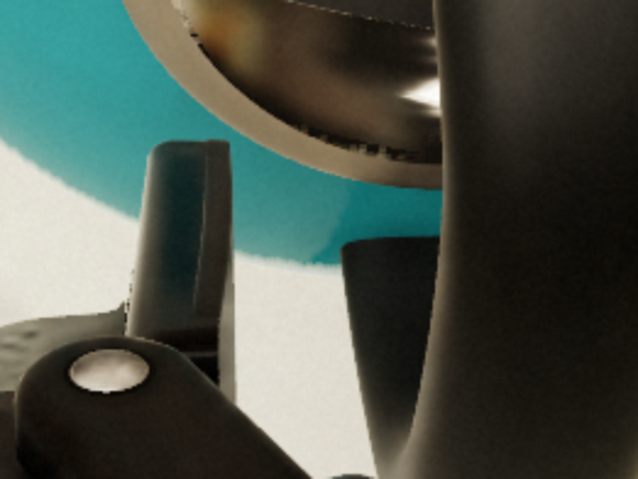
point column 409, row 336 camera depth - 27.3 cm.
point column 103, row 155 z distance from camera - 27.8 cm.
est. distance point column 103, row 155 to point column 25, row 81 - 1.7 cm.
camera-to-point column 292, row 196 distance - 27.5 cm.
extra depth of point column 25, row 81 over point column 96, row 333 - 13.7 cm.
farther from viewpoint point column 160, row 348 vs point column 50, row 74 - Point column 50, row 74.
